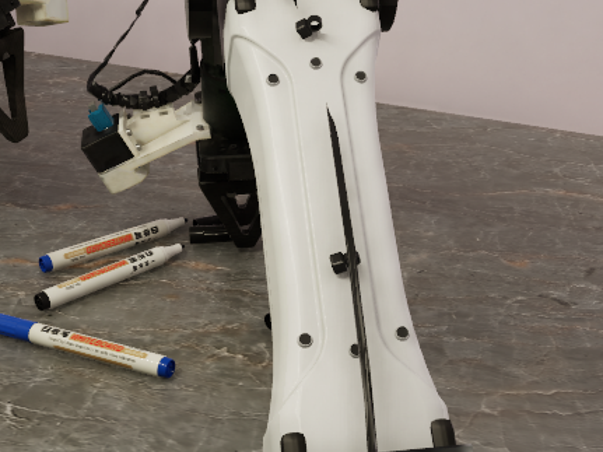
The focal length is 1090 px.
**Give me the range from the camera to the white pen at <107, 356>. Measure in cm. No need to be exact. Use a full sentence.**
Measured from the camera, the white pen at <107, 356> is 70 cm away.

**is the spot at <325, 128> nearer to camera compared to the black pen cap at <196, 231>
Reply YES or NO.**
YES

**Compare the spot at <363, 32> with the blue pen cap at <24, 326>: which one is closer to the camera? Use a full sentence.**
Of the spot at <363, 32> and the blue pen cap at <24, 326>, the one in front from the camera's view is the spot at <363, 32>.

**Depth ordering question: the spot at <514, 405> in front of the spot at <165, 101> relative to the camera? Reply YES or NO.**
YES

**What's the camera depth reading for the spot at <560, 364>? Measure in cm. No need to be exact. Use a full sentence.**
The spot at <560, 364> has a depth from the camera of 70 cm.

